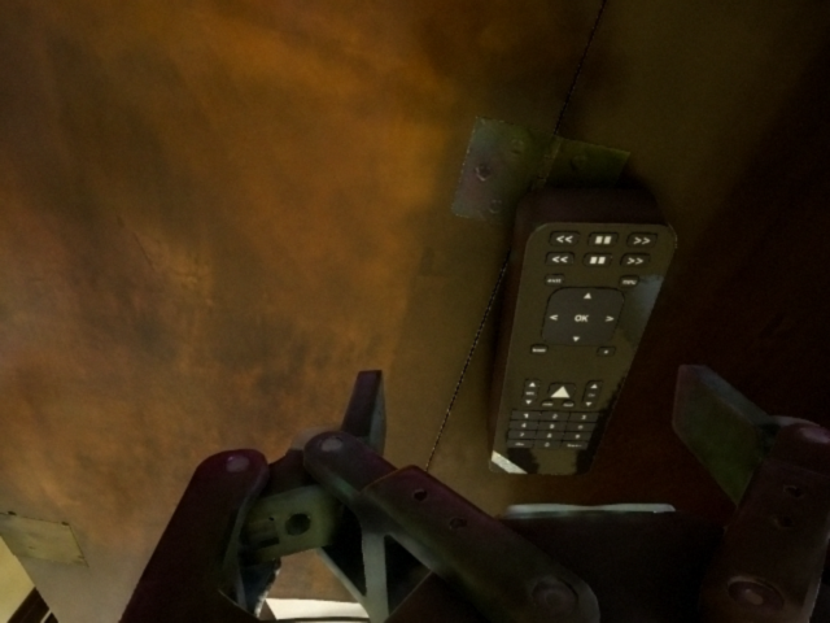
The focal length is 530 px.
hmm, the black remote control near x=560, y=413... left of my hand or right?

It's right for the black remote control near x=560, y=413.

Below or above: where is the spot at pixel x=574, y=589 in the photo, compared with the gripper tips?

In the photo, the spot at pixel x=574, y=589 is below the gripper tips.

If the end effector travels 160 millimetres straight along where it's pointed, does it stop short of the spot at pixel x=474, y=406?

Nope

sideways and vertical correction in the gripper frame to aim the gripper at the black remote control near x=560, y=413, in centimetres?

You'd move 4 centimetres right and 5 centimetres down.

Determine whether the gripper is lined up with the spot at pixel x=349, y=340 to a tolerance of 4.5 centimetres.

Nope

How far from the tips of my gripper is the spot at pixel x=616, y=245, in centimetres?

Around 7 centimetres, I'd say.

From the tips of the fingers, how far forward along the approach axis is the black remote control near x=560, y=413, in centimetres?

8 centimetres along the approach axis.

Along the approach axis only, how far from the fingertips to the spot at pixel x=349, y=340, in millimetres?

About 100 millimetres.

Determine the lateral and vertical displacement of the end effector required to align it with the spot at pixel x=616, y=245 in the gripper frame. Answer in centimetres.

Shift 4 centimetres right and 4 centimetres up.

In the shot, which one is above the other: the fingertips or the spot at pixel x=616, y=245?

The spot at pixel x=616, y=245 appears above the fingertips in the shot.

